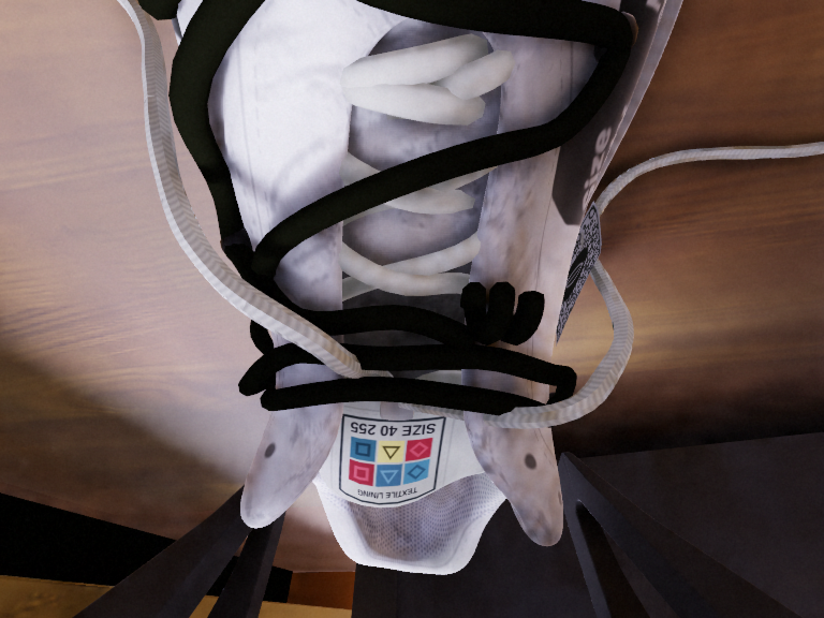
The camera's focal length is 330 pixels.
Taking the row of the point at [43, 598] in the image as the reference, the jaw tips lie above it.
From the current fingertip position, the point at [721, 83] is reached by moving 0.093 m to the right, 0.124 m up and 0.041 m forward.
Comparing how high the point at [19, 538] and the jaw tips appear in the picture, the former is lower.
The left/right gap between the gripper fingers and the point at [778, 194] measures 0.142 m to the right.
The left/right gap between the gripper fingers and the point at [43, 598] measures 0.313 m to the left.
